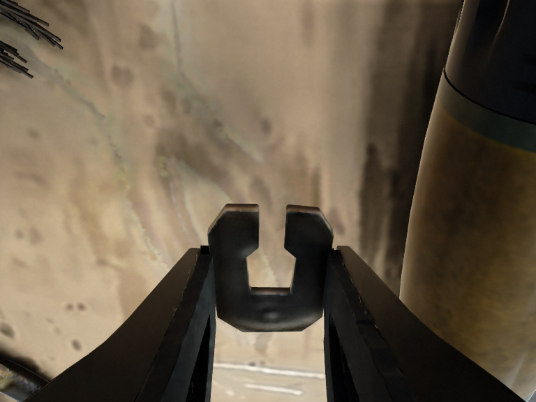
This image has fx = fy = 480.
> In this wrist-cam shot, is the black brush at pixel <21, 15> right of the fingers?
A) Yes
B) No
B
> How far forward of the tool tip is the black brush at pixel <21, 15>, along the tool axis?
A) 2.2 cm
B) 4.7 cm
A
